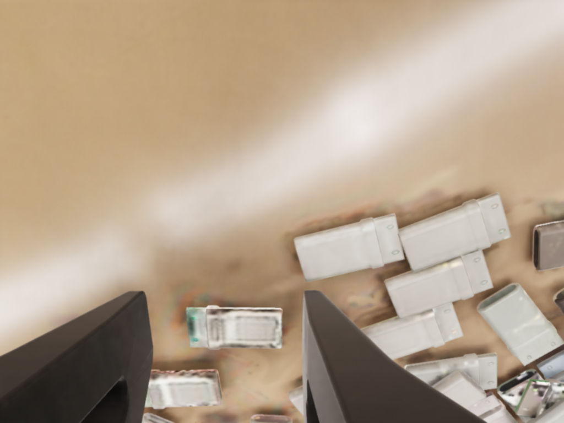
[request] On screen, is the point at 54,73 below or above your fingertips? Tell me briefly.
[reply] The point at 54,73 appears above the fingertips in the photo.
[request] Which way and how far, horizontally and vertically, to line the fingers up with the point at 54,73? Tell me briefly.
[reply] 2.4cm left and 4.1cm up, roughly.
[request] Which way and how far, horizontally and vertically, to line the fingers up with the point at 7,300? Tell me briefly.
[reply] 4.0cm left and 0.1cm up, roughly.
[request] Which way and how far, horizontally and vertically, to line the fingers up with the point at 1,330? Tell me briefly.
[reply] 4.3cm left and 0.6cm down, roughly.
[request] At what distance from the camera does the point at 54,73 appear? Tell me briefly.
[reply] Depth: 7.7cm.
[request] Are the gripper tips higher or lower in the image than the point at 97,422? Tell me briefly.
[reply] The gripper tips are higher in the image.
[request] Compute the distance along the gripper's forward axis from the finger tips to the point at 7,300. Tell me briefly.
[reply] About 0.5cm along the axis.
